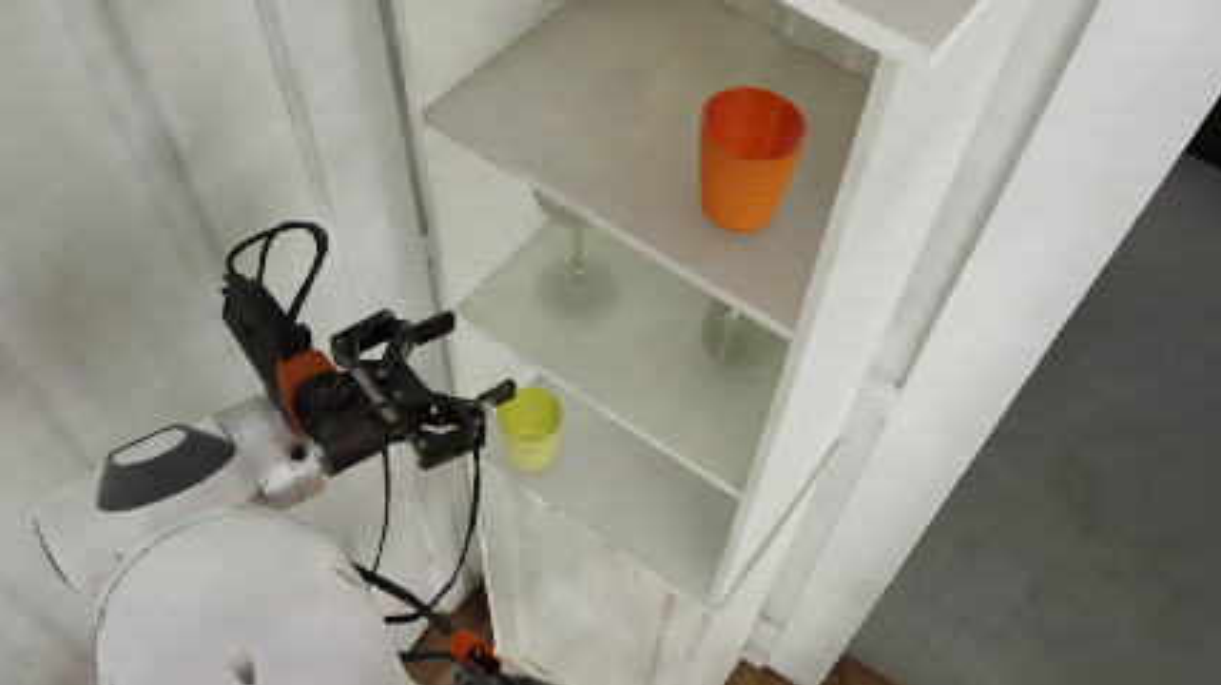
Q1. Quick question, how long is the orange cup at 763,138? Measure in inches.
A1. 4.0

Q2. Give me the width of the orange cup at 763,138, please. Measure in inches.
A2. 2.7

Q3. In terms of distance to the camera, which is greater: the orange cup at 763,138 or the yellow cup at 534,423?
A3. yellow cup

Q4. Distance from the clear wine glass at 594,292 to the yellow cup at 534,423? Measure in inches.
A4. 9.7

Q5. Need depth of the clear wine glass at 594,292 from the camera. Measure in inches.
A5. 40.3

